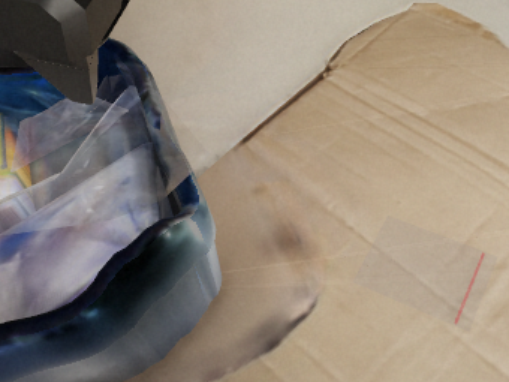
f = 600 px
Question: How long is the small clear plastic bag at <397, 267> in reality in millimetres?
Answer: 78

